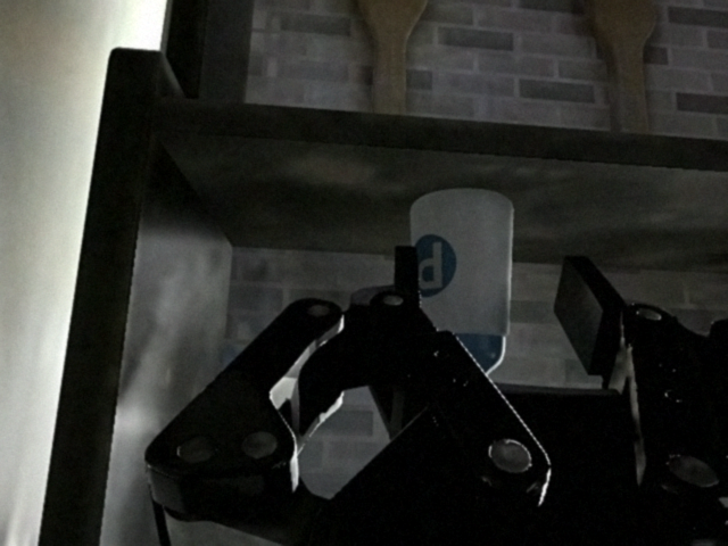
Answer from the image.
Between pixel (628,372) and pixel (413,16), the more distant from the lens is pixel (413,16).
The straight-line distance between pixel (423,372) and pixel (361,327) is 1.4 inches.
The image puts pixel (484,399) at a depth of 3.3 inches.
Looking through the camera, pixel (423,372) is about 3.6 inches away.
The camera sees pixel (372,512) at a depth of 2.8 inches.
Pixel (361,327) appears at a camera distance of 4.9 inches.
The distance between the lens and pixel (573,290) is 6.1 inches.
